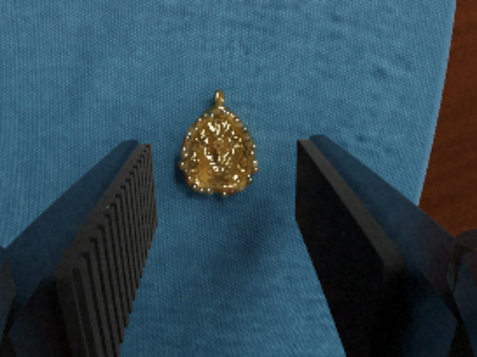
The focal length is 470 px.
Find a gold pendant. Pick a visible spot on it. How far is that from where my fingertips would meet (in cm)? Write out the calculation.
Where the fingertips would meet: pixel (225, 181), depth ≈ 11.0 cm
Gold pendant: pixel (214, 163), depth ≈ 12.3 cm
Forward = object depth − fingertip depth = 12.3 − 11.0 = 1.3 cm
Right of the fingertips ≈ -0.3 cm
Down from the fingertips ≈ -0.7 cm
Straight-line distance = √(forward² + right² + down²) = √(1.3² + (-0.3)² + (-0.7)²) = 1.5 cm
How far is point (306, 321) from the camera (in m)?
0.15
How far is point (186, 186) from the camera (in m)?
0.13
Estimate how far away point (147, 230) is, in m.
0.10
